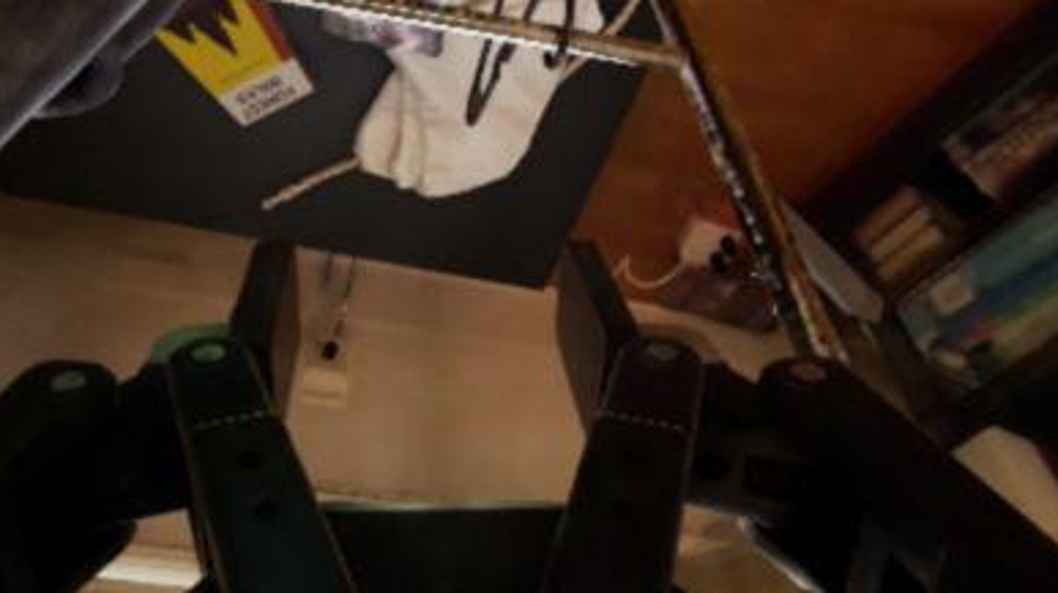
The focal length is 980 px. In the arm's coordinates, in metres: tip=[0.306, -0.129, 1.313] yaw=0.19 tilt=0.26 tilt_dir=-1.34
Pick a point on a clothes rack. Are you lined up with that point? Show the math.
Clothes rack: pixel (772, 233)
Spot straight below the gripper: above the picture
Gap right in the picture ≈ 0.197 m
Gap up in the picture ≈ -0.223 m
Picture right, in the arm's axes = (cos(yaw), sin(yaw)) = (cos(0.19), sin(0.19)) = (0.982, 0.189)
Picture up, in the arm's axes = (-sin(yaw), cos(yaw)) = (-0.189, 0.982)
Move = gap right · picture right + gap up · picture up = 0.197 · (0.982, 0.189) + (-0.223) · (-0.189, 0.982) = (0.236, -0.182) m
Target = tip + move = (0.306, -0.129) + (0.236, -0.182) = (0.542, -0.311) m
Distance to move = √(0.236² + (-0.182)²) = 0.298 m
Lined up (within 0.02 m)? 0.298 ≥ 0.02, so no
